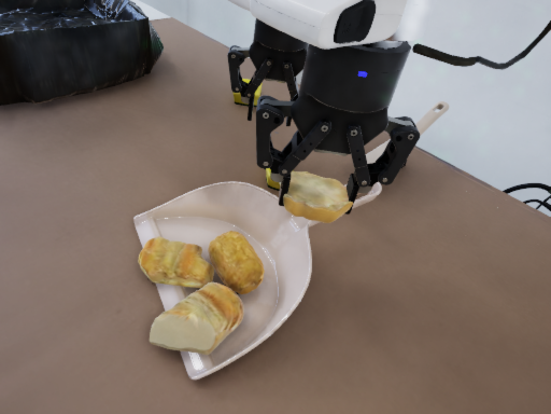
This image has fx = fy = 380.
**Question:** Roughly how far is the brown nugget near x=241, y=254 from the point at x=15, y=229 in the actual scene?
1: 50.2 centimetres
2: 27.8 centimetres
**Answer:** 2

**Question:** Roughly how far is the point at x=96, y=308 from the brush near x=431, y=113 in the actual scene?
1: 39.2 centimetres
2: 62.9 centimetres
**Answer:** 2

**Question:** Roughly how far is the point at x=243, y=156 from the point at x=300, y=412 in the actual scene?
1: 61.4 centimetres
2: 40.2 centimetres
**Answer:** 2

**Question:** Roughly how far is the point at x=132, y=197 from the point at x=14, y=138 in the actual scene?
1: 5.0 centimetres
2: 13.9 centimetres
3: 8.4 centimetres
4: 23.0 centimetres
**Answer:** 4

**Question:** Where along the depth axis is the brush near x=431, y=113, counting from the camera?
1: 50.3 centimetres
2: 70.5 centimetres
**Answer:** 2

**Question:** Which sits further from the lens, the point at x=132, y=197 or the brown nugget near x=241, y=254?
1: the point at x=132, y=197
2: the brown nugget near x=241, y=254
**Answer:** 1

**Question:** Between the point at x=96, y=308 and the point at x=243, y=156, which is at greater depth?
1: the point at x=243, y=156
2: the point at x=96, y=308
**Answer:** 1

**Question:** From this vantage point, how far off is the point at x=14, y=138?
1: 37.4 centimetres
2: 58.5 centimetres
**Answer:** 2

